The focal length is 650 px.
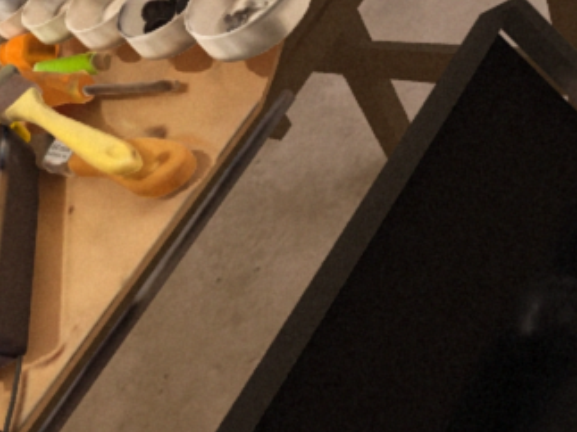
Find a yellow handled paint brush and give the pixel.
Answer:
(6,91)

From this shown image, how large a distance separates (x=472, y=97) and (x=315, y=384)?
0.877 feet

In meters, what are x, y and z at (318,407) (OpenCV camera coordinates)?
(0.021, 0.139, 0.475)

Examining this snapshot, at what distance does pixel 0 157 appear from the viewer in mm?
421

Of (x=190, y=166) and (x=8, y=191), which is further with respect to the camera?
(x=8, y=191)

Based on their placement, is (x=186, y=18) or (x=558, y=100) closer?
(x=186, y=18)

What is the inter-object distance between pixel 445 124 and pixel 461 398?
0.718 feet

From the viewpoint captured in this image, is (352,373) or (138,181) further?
(352,373)

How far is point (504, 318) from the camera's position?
0.554 metres

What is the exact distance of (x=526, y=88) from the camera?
58.1cm

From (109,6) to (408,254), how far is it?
30.3 centimetres

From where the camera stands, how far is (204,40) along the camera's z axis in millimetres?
365

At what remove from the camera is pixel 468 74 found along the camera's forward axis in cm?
53.0

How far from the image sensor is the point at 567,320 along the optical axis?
58.3 cm

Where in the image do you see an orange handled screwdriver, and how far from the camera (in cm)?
(61, 93), 48.1 cm

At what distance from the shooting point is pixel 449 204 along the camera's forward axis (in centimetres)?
53.8

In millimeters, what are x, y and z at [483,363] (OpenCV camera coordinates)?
(154, 118, 541)

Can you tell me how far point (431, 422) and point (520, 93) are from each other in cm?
28.3

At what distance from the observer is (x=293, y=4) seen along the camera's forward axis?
35.8 cm
